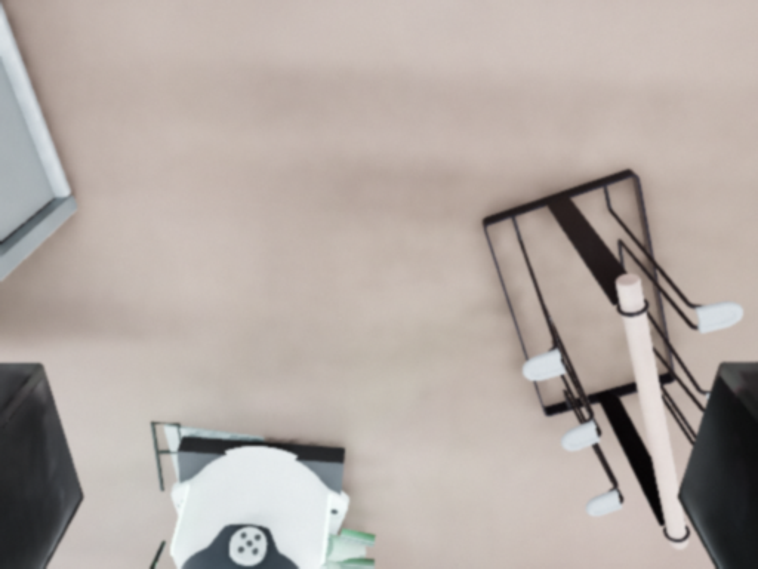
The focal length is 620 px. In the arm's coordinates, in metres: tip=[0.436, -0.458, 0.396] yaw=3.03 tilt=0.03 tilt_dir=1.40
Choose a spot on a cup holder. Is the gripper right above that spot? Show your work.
Cup holder: at (656, 466)
Going straight down, the gripper lands at: (380, 1)
Offset right in the picture ≈ 0.193 m
Offset up in the picture ≈ -0.280 m
Picture right, in the arm's axes = (cos(yaw), sin(yaw)) = (cos(3.03), sin(3.03)) = (-0.994, 0.111)
Picture up, in the arm's axes = (-sin(yaw), cos(yaw)) = (-0.111, -0.994)
Move = offset right × picture right + offset up × picture up = 0.193 × (-0.994, 0.111) + (-0.280) × (-0.111, -0.994) = (-0.161, 0.300) m
Target = tip + move = (0.436, -0.458) + (-0.161, 0.300) = (0.275, -0.158) m
Distance to move = √((-0.161)² + 0.300²) = 0.340 m
Lined up (within 0.02 m)? 0.340 ≥ 0.02, so no
